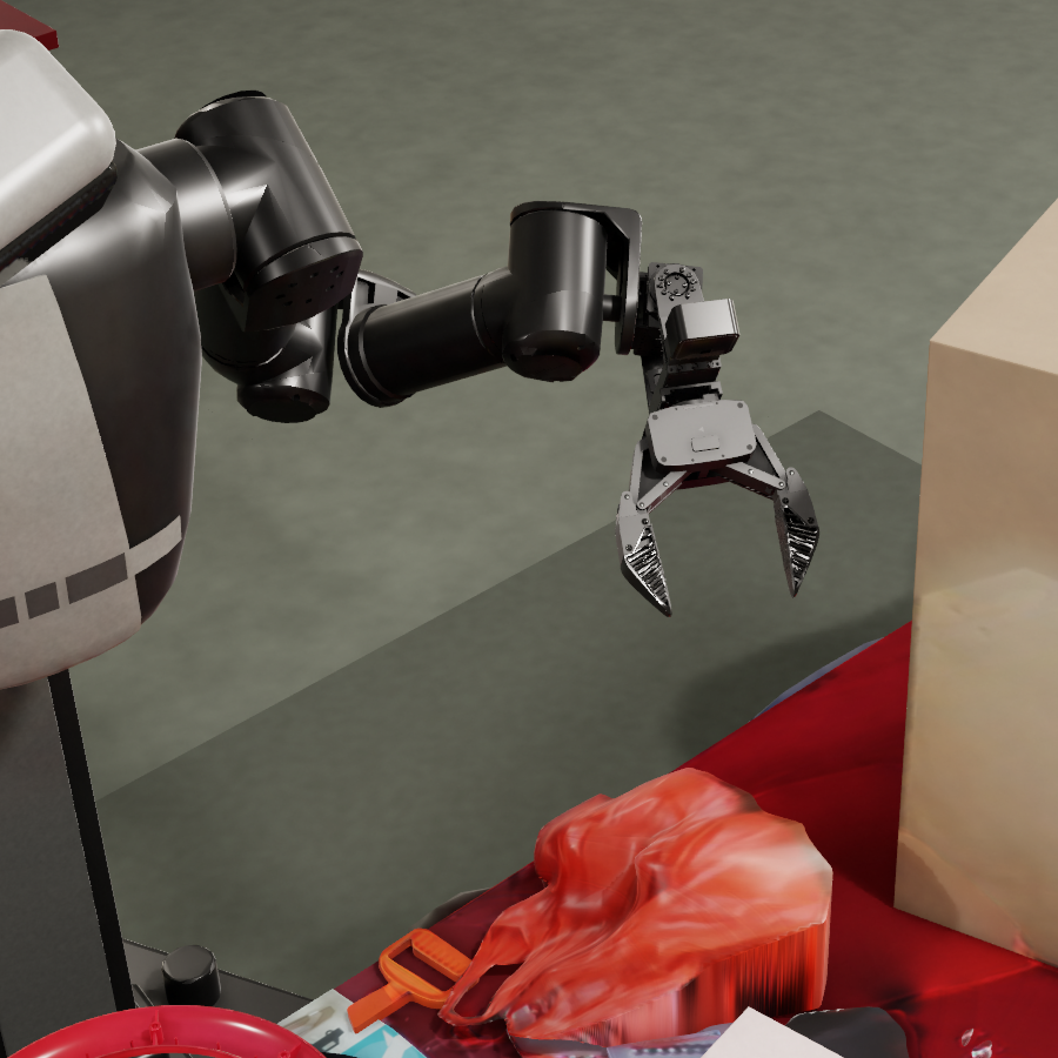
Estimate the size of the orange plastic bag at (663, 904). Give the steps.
Actual size ≈ 27.5 cm
Edge pixels: (486, 932), (832, 878)
Apparent size = sqrt((832 - 486)^2 + (932 - 878)^2) = 350 px
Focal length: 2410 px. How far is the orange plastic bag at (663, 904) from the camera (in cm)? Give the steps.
Depth = focal length * actual size / apparent size = 2410 * 27.5 / 350 = 189.4 cm
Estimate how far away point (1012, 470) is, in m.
1.62
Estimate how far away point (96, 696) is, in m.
3.28
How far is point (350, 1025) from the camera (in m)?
1.80
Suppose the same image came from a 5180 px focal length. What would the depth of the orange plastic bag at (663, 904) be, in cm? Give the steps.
Depth = focal length * actual size / apparent size = 5180 * 27.5 / 350 = 407.0 cm
